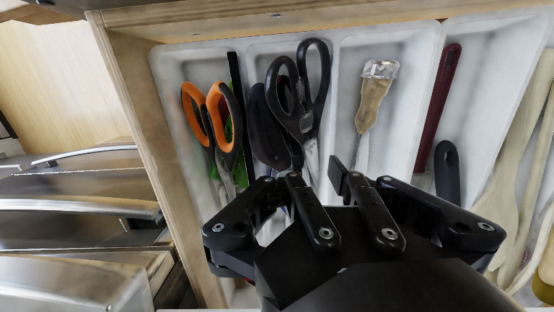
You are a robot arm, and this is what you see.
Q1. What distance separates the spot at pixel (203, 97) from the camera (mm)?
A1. ~203 mm

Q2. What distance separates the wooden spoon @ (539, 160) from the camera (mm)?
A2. ~219 mm

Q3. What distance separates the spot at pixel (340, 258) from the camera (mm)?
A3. ~69 mm

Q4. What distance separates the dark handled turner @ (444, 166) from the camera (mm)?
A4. ~233 mm

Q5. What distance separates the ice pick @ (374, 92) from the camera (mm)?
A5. ~201 mm

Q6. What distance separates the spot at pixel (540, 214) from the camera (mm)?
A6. ~238 mm

